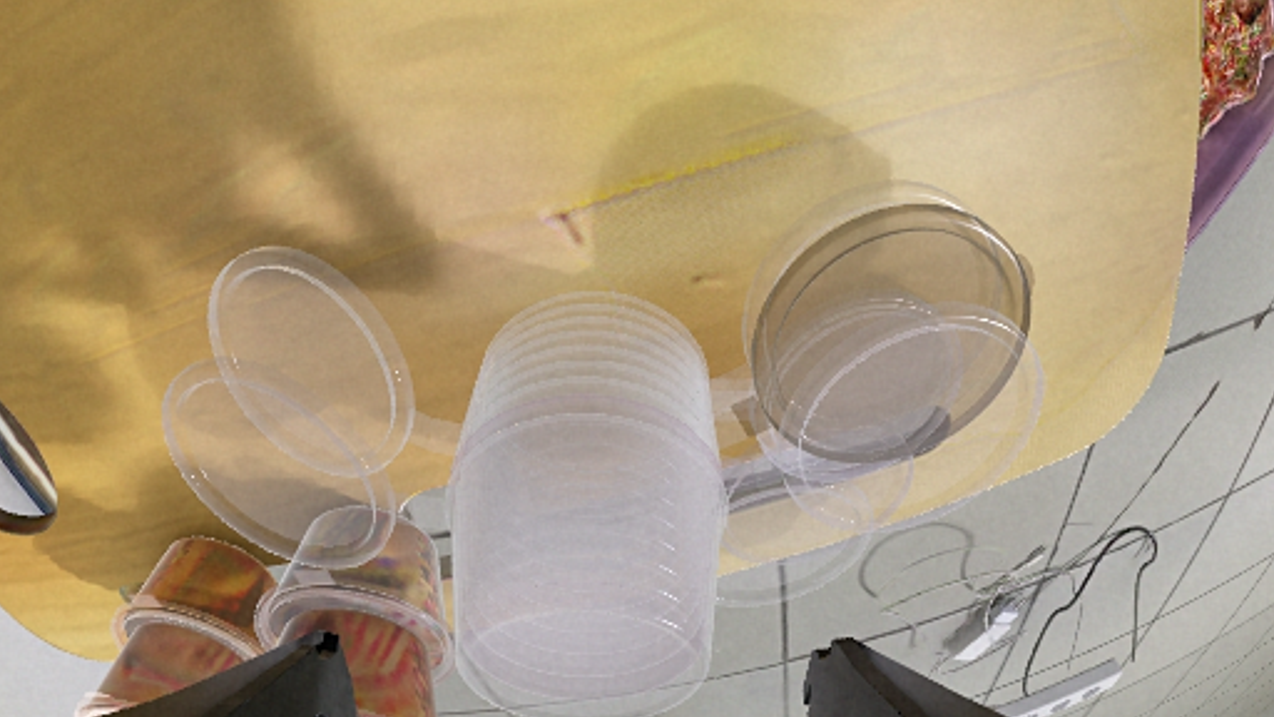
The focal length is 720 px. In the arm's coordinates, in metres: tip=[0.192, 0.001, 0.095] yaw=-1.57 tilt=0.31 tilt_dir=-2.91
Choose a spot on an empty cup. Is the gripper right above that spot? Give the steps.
Empty cup: at (551, 636)
Going straight down, the gripper lands at: (576, 636)
Error right in the picture ≈ -0.004 m
Error up in the picture ≈ 0.000 m
Picture right, in the arm's axes = (cos(yaw), sin(yaw)) = (cos(-1.57), sin(-1.57)) = (0.001, -1.000)
Picture up, in the arm's axes = (-sin(yaw), cos(yaw)) = (1.000, 0.001)
Move = error right * picture right + error up * picture up = -0.004 * (0.001, -1.000) + 0.000 * (1.000, 0.001) = (0.000, 0.004) m
Target = tip + move = (0.192, 0.001) + (0.000, 0.004) = (0.192, 0.005) m
Distance to move = sqrt(0.000^2 + 0.004^2) = 0.004 m
Lined up (within 0.02 m)? 0.004 < 0.02, so yes
